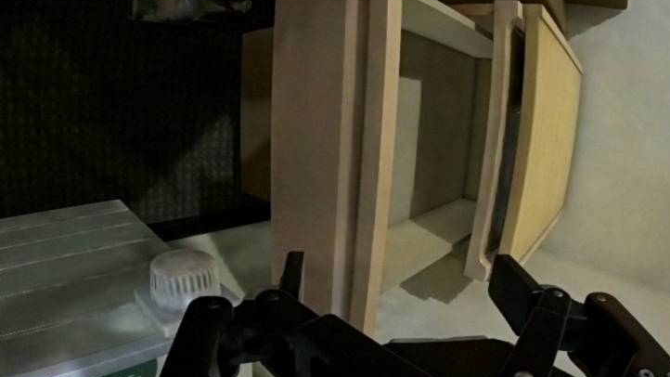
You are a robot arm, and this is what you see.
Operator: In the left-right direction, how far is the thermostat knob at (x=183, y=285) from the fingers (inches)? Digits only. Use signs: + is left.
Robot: 5.9
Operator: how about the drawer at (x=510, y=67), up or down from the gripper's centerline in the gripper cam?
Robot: up
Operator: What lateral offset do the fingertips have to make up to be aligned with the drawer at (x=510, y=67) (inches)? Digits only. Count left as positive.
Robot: -8.3
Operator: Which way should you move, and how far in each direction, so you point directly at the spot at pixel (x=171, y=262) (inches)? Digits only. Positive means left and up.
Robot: (6.7, -2.2)
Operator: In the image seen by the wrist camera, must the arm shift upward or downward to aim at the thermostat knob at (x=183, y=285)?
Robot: down
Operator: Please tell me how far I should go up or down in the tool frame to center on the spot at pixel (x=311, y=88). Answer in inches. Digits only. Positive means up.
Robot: 3.3
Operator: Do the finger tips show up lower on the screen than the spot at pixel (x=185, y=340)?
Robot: no
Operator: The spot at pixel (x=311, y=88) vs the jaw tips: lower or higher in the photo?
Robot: higher
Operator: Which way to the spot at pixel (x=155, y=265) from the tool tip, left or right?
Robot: left
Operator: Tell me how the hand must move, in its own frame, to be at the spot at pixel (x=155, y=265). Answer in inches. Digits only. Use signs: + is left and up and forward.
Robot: (7.1, -2.2, 3.8)
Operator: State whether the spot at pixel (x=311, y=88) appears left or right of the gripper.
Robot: left
